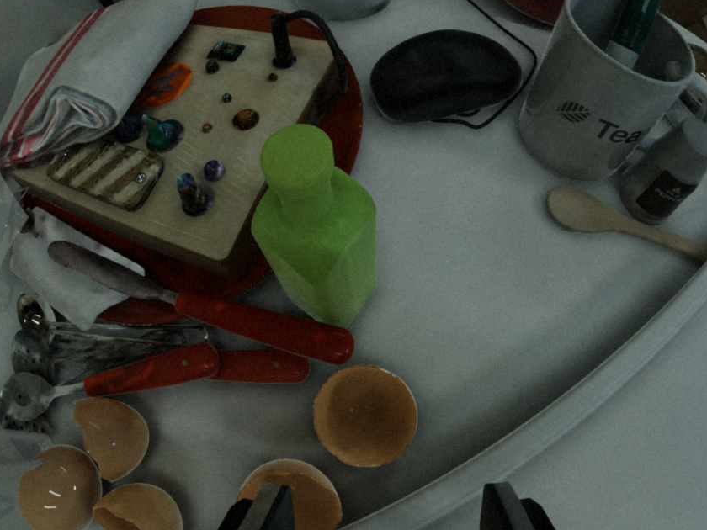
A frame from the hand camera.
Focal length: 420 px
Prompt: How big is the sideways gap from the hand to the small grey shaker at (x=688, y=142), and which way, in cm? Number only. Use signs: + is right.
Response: 16.5

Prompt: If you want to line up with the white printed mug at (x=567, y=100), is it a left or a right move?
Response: right

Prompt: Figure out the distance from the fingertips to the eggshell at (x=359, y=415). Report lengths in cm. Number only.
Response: 9.0

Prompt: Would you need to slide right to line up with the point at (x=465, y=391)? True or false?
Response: True

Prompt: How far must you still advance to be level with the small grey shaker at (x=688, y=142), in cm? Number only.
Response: 7.7

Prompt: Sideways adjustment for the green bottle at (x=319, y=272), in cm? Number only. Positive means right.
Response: -2.2

